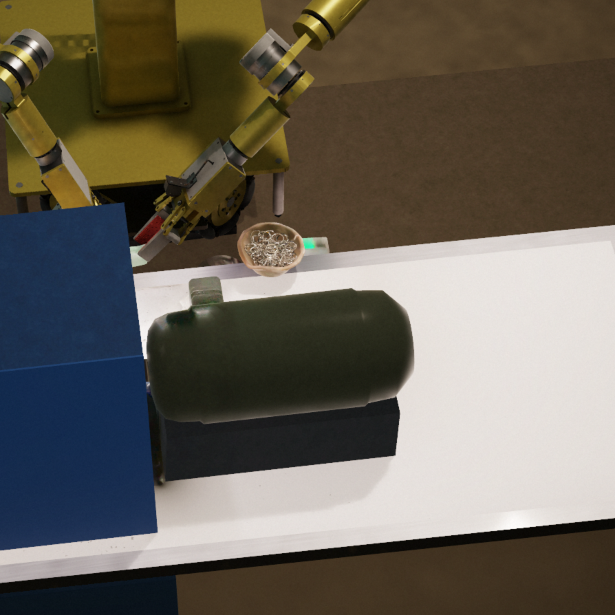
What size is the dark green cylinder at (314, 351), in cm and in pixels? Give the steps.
Real size ~ 38.7 cm
Edges: (148, 370), (413, 340)
Size in pixels = sqrt((413 - 148)**2 + (370 - 340)**2) = 267 px
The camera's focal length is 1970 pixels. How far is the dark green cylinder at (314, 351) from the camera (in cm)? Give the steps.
Depth = focal length * real size / size in pixels = 1970 * 38.7 / 267 = 285.5 cm
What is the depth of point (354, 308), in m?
2.85
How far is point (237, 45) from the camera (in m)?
3.68
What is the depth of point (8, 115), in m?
2.94
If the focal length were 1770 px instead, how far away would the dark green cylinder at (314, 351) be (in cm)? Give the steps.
Depth = focal length * real size / size in pixels = 1770 * 38.7 / 267 = 256.6 cm
